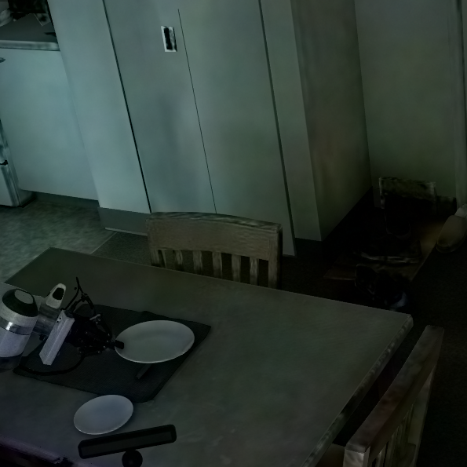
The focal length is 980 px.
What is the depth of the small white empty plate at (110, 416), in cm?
223.3
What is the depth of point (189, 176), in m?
4.315
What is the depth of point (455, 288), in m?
3.898
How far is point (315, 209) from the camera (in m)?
4.065
